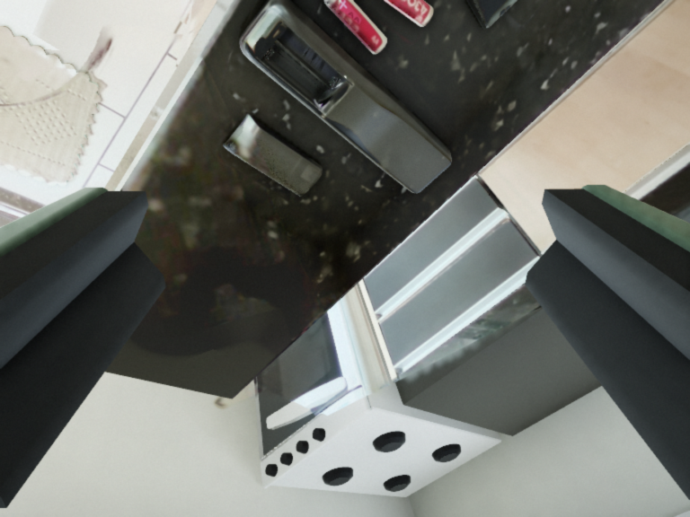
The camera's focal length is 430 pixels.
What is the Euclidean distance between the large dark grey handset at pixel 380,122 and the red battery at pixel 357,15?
0.076 m
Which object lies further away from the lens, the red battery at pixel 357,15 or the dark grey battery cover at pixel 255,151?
The dark grey battery cover
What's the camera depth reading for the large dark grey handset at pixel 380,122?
0.337 m
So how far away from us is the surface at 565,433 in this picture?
1.309 m
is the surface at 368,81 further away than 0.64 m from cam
No
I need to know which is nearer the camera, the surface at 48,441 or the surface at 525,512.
The surface at 48,441
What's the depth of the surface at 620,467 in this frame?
1.180 m
